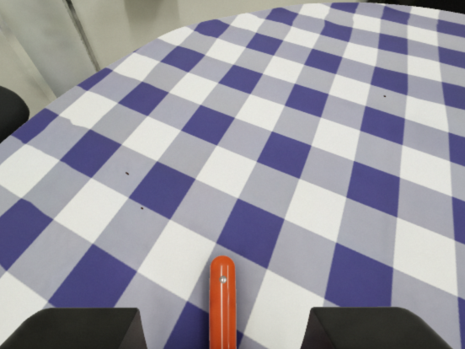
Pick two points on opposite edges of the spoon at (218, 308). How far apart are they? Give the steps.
Physical span ≈ 1.7 cm
Edges: (208, 308), (235, 308)
Apparent span = 235 - 208 = 27 px
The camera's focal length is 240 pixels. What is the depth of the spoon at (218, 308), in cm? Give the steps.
Distance from the camera = focal length × physical span / apparent span = 240 × 1.7 / 27 = 15.1 cm
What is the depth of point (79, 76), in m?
1.219
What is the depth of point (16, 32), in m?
1.032
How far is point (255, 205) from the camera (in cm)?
20.3
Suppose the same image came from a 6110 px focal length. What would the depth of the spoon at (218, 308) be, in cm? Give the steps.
Distance from the camera = focal length × physical span / apparent span = 6110 × 1.7 / 27 = 384.7 cm
